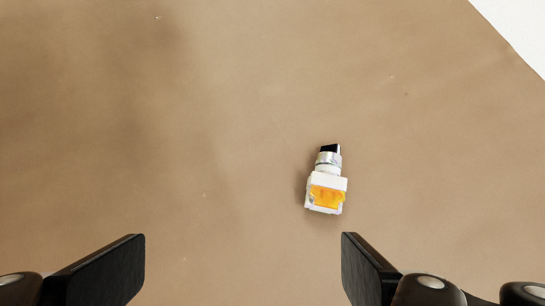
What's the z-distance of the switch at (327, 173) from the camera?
24.4cm.
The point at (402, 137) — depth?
29.5cm.
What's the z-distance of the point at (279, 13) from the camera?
35.7cm.
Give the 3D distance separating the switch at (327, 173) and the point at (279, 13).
26.4cm.
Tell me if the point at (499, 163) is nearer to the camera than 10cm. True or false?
False.
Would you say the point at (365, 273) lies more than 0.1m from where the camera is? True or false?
False.
